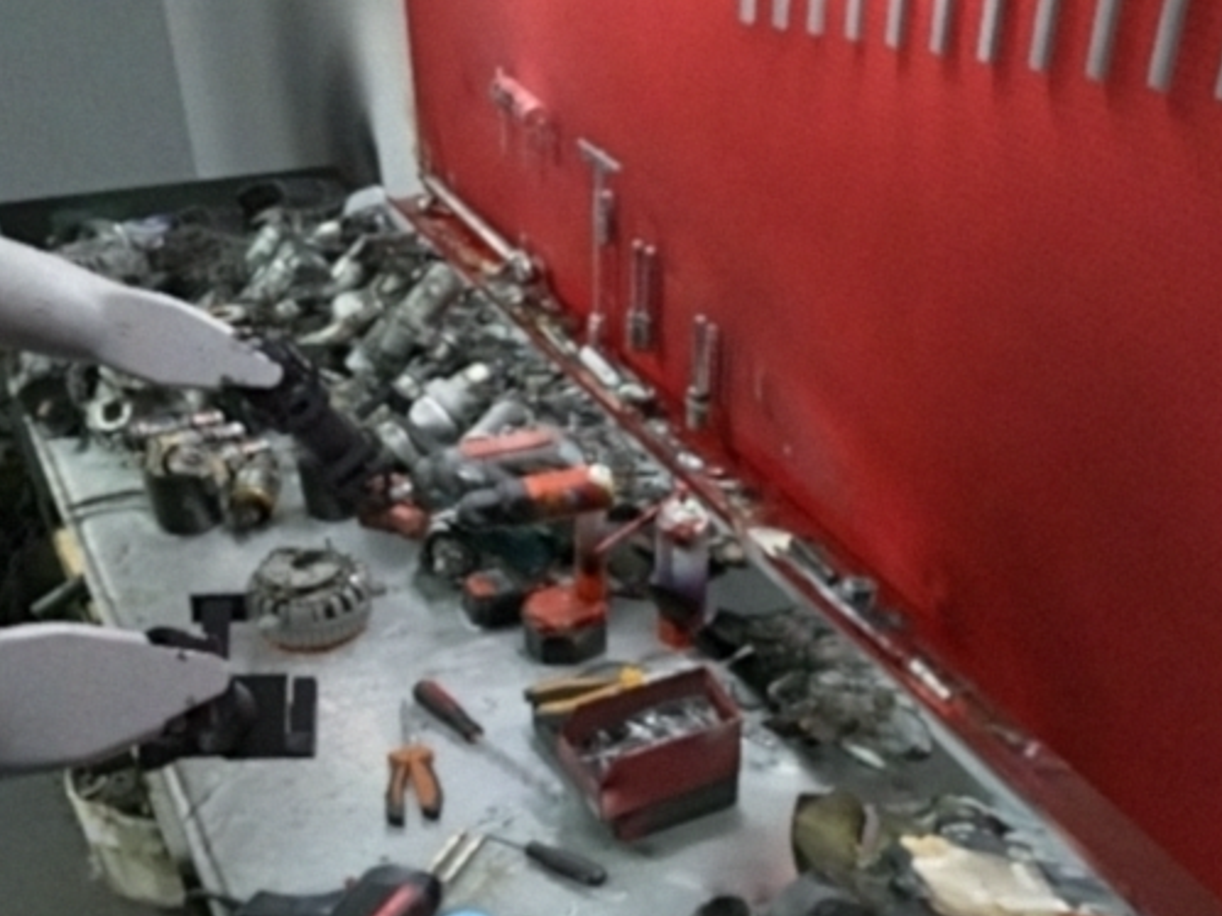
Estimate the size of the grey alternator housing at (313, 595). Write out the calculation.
Physical span ≈ 13.4 cm
Edge pixels: (269, 645), (350, 555)
Span in the image = √((350 - 269)² + (645 - 555)²) = 121 px
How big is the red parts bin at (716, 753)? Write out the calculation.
Physical span ≈ 17.3 cm
Edge pixels: (566, 769), (738, 710)
Span in the image = √((738 - 566)² + (769 - 710)²) = 182 px
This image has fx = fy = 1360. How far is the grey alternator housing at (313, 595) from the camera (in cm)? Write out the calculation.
Distance = focal length · physical span / span in the image = 1360 · 13.4 / 121 = 150.6 cm
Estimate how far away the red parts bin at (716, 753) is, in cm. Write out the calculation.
Distance = focal length · physical span / span in the image = 1360 · 17.3 / 182 = 129.3 cm
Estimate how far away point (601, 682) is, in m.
1.407
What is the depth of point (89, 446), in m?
1.826
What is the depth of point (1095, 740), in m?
1.222
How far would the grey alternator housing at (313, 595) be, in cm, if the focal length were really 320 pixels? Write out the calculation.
Distance = focal length · physical span / span in the image = 320 · 13.4 / 121 = 35.4 cm
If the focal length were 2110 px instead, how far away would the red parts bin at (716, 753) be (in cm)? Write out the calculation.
Distance = focal length · physical span / span in the image = 2110 · 17.3 / 182 = 200.6 cm
